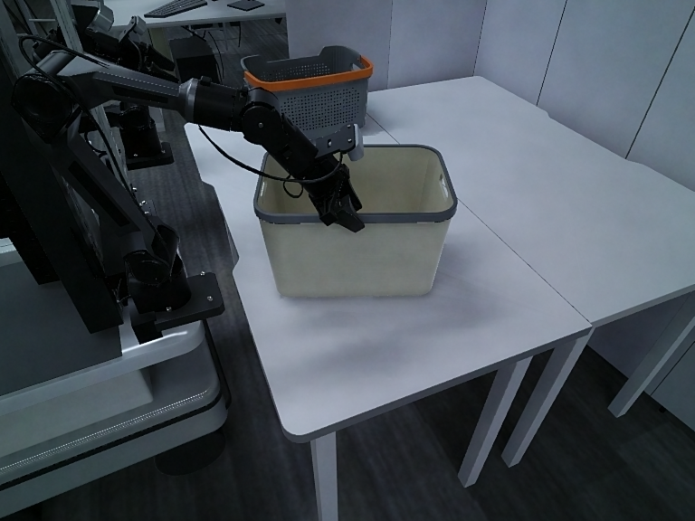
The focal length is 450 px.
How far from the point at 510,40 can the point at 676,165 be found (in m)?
0.754

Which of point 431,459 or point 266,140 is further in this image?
point 431,459

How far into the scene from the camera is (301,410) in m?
0.704

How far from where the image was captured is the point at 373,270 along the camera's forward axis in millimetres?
836

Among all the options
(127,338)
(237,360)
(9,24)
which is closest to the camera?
(9,24)

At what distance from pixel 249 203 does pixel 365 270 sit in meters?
0.446

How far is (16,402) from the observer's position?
35.38 inches

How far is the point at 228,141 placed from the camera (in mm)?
1392

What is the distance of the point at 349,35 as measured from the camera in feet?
5.171

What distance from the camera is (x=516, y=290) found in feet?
2.970

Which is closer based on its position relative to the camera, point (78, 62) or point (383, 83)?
point (78, 62)

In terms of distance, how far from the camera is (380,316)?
2.798 ft

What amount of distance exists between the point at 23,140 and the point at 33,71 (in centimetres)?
26.2

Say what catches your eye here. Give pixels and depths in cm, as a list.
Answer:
- grey perforated basket [295,86]: 125.9 cm

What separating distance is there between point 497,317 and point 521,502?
30.72 inches

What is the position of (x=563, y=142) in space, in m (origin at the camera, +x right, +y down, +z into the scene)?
(0.674, -0.369, 1.396)

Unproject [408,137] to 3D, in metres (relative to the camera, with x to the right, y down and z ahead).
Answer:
(0.194, -0.392, 1.420)

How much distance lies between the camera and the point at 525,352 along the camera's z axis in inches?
31.17
